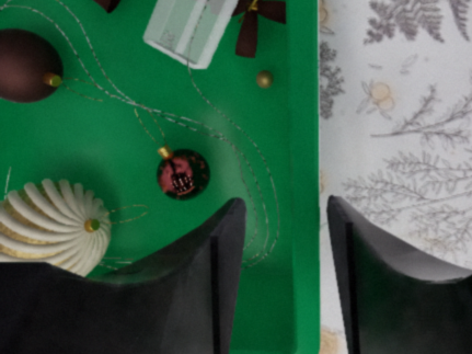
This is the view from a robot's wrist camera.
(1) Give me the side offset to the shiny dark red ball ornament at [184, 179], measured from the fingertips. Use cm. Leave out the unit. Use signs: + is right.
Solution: -5.4
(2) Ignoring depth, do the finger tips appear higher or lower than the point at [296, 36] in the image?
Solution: lower
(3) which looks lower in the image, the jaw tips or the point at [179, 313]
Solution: the point at [179, 313]
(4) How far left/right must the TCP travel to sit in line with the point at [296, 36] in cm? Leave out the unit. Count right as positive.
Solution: 0.3
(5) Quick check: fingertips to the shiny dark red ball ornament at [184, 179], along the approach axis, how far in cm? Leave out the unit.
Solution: 3.1
